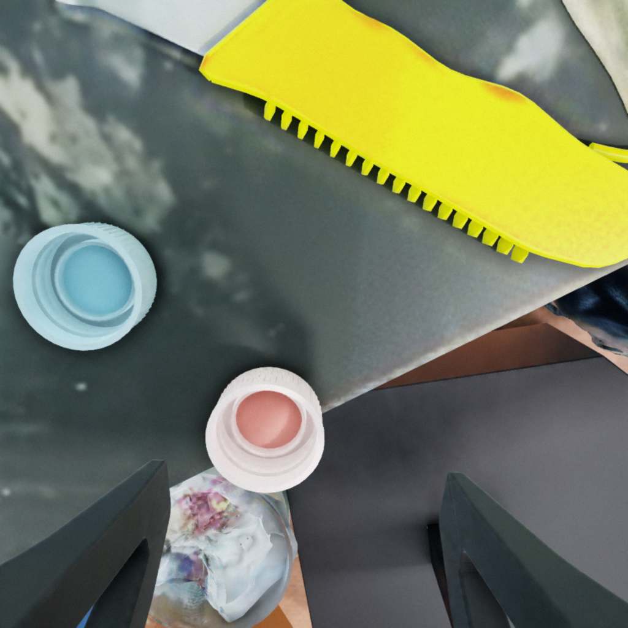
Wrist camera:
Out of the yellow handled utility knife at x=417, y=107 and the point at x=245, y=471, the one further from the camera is the point at x=245, y=471.
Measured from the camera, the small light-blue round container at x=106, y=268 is 14.1 centimeters away.
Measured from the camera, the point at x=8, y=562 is 6.6 centimeters away.
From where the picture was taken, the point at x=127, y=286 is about 14.2 centimeters away.
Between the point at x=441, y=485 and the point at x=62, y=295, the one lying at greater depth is the point at x=441, y=485.
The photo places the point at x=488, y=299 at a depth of 14.7 centimeters.
